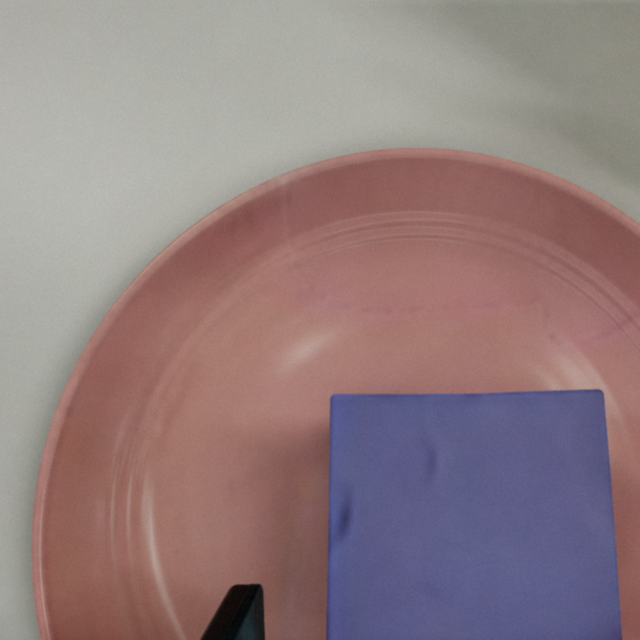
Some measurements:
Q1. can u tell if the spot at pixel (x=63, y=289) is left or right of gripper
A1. left

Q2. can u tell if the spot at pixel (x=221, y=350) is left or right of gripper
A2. left

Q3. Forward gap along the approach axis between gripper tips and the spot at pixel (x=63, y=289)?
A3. 0.069 m

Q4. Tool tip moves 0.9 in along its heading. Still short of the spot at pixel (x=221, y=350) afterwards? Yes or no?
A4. yes

